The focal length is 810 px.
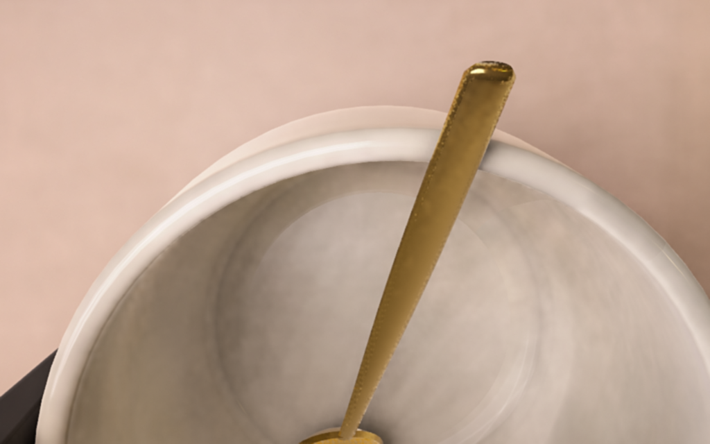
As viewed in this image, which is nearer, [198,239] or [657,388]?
[657,388]

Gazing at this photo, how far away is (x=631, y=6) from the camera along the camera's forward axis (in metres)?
0.185

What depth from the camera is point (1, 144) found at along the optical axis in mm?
189

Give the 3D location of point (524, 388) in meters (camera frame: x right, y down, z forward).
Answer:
(0.035, 0.035, 0.168)

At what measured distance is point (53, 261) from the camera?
192mm

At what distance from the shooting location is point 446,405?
0.558 feet

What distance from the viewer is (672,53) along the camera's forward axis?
0.186 metres

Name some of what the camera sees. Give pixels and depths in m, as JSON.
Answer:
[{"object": "gold utensil", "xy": [423, 240], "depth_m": 0.096}]

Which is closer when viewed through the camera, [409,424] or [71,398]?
[71,398]

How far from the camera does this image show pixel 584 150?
189mm

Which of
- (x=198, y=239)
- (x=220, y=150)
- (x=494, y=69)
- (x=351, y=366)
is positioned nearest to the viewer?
(x=494, y=69)

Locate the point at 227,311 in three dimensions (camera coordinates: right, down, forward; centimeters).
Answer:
(-2.6, 1.9, 16.7)

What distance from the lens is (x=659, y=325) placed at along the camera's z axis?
0.110 m

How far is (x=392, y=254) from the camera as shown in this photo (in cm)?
16.6

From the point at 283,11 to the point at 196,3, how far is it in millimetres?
20

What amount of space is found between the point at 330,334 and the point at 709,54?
0.355 feet

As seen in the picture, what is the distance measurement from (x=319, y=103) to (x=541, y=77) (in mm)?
52

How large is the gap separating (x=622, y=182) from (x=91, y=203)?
4.93 inches
